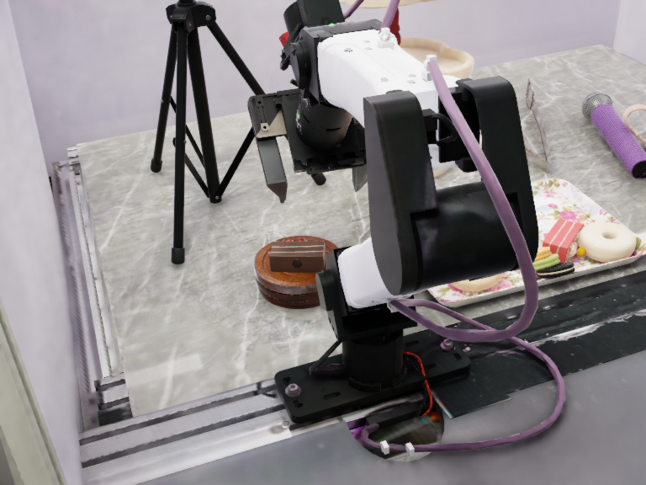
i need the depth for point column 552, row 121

130.7 cm

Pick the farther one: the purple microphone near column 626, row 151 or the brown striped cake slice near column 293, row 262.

the purple microphone

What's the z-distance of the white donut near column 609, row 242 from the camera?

93.4 cm

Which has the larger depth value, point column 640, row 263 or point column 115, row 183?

point column 115, row 183

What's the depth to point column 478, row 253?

46.1 cm

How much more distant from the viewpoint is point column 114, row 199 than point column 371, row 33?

53.7 cm

